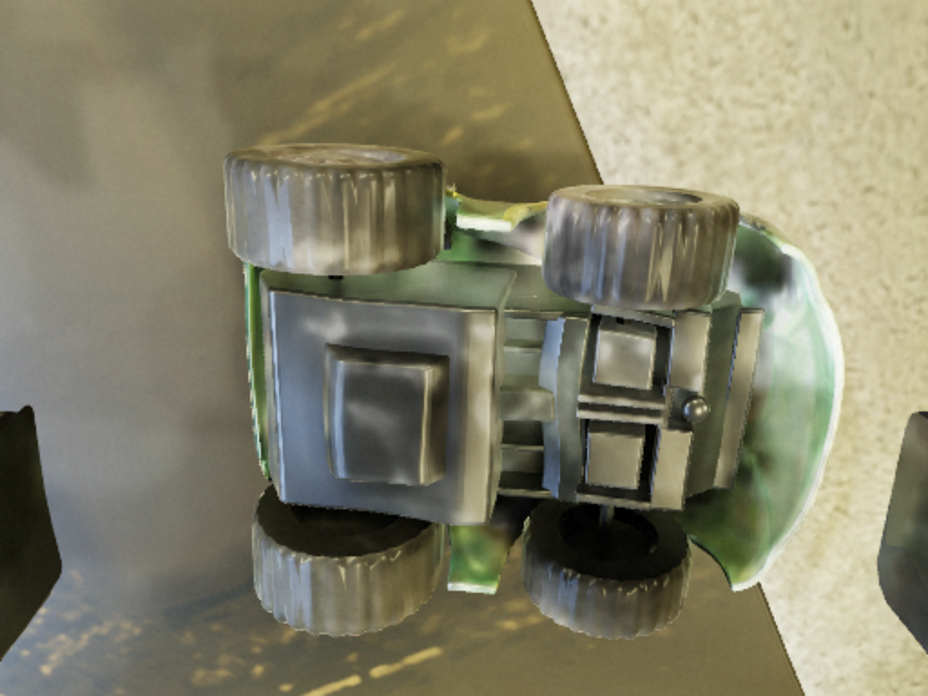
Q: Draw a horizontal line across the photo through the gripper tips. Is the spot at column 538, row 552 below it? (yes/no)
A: yes
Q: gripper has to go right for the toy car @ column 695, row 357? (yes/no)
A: yes
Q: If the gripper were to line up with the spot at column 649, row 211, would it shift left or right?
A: right
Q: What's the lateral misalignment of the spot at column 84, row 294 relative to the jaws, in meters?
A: left: 0.07 m
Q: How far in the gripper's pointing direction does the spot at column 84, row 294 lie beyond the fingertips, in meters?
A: 0.06 m
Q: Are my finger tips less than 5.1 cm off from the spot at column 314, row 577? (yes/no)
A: yes
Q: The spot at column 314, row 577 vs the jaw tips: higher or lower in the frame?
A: lower
